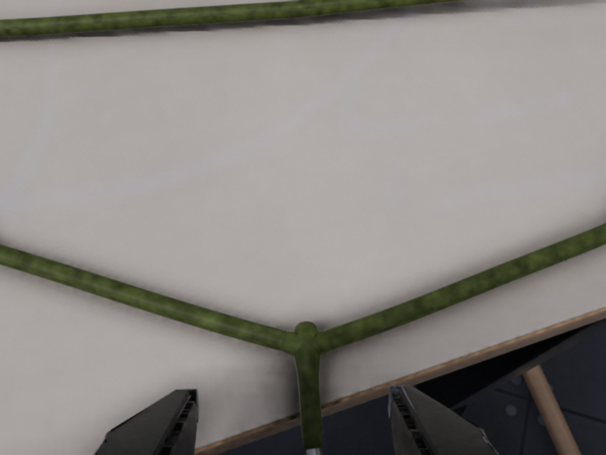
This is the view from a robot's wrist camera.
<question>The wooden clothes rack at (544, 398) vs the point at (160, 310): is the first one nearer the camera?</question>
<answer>no</answer>
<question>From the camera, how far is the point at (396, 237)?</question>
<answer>In camera coordinates, the point at (396, 237) has a depth of 13.6 centimetres.</answer>
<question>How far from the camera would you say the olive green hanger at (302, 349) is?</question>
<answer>The camera's distance to the olive green hanger at (302, 349) comes out to 11.9 centimetres.</answer>
